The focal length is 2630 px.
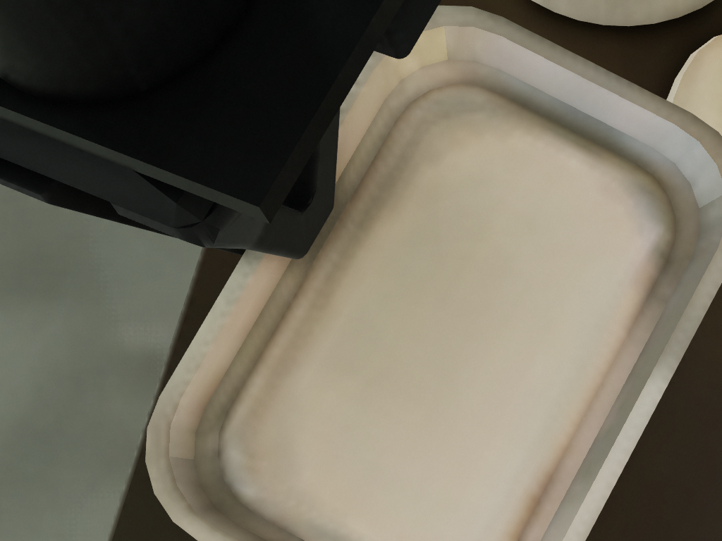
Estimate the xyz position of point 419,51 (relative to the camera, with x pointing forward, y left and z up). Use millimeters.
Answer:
(558, -12, 47)

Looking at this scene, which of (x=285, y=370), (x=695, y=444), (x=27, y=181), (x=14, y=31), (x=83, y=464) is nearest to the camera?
(x=14, y=31)

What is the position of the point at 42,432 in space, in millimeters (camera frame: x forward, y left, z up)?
(1096, 133, -68)

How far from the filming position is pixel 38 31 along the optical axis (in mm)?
428

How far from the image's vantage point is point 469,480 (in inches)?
20.95

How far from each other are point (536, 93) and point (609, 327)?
5.4cm

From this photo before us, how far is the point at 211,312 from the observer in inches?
21.06

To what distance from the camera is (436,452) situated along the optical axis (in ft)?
1.751

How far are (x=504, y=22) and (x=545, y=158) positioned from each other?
0.030 m

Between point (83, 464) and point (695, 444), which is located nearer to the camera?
point (695, 444)

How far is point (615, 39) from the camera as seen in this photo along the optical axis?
68.0 centimetres

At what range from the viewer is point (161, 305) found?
111.5 centimetres

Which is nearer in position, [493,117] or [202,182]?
[202,182]

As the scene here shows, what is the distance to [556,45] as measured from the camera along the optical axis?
1.818ft

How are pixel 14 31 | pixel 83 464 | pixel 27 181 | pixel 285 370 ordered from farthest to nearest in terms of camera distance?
pixel 83 464, pixel 285 370, pixel 27 181, pixel 14 31

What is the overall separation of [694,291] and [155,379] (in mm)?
587

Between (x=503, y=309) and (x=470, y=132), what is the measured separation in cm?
4.0

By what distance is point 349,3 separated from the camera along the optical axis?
17.38 inches

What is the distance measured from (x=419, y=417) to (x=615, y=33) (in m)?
0.180

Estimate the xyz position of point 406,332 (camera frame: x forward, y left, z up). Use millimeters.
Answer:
(541, -9, -13)

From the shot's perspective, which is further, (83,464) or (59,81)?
(83,464)

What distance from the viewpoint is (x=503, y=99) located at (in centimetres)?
55.9
